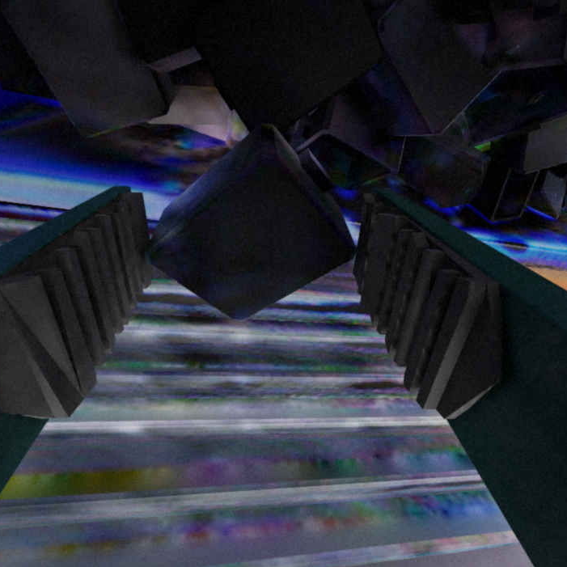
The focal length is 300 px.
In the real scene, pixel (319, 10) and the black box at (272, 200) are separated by 5.0 centimetres, point to point.
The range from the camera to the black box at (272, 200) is 5.9 centimetres.
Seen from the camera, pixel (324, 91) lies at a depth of 7.5 centimetres.
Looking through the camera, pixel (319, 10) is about 6.4 centimetres away.
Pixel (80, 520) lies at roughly 8.4 centimetres from the camera.
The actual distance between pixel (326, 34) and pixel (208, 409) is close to 11.8 centimetres.
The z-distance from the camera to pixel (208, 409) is 10.9 centimetres.
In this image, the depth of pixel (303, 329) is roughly 14.2 centimetres.
